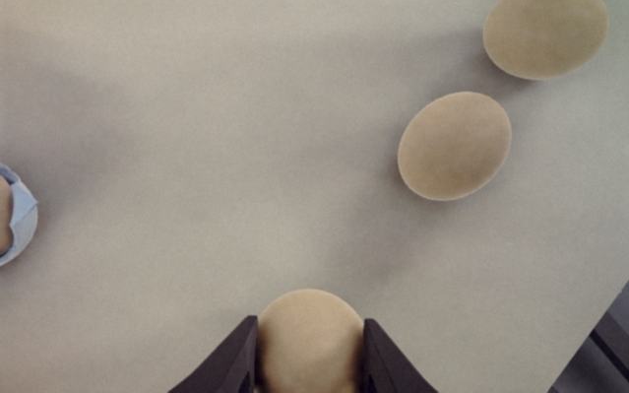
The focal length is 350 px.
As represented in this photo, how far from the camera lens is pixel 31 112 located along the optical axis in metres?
0.171

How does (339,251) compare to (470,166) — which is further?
(339,251)

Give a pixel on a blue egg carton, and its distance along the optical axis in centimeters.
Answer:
[21,220], 13.0 centimeters

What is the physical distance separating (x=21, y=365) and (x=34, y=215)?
6.5 centimetres

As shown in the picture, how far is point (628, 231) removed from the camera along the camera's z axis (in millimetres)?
164

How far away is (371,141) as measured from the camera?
170 mm

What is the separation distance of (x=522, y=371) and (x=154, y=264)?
0.169 m

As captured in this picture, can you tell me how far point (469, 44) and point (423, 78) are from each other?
0.101 feet

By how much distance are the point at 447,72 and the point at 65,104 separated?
0.190 m

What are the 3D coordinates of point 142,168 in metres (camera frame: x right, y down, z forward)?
(-0.082, -0.013, 0.167)

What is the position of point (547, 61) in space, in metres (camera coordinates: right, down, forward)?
(0.099, -0.057, 0.149)

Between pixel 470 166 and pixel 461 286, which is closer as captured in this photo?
pixel 470 166

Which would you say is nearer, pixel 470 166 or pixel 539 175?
pixel 470 166

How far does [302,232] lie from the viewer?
0.531 ft

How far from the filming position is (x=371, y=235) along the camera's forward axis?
162 mm

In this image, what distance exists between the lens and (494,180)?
0.549 feet

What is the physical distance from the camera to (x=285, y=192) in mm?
165

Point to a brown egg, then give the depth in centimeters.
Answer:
(461,163), 13.0 centimeters

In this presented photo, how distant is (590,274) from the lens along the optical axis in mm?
160
